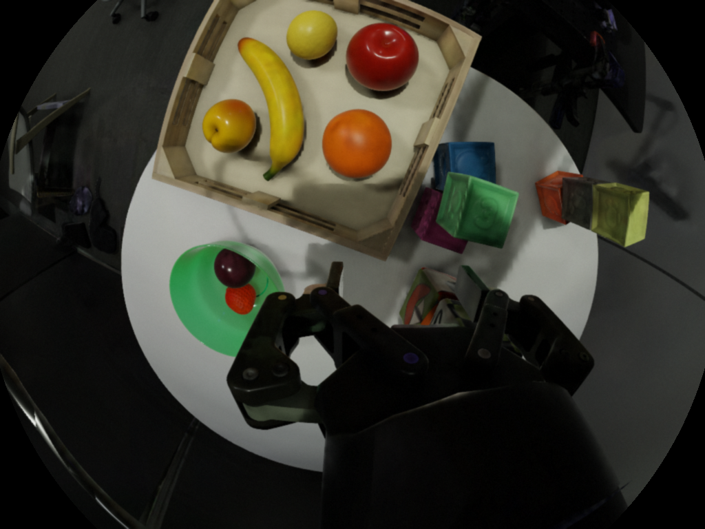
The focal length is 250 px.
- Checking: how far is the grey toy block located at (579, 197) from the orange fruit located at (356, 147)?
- 26.2 cm
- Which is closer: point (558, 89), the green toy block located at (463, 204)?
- The green toy block located at (463, 204)
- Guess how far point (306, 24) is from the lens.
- 16.5 cm
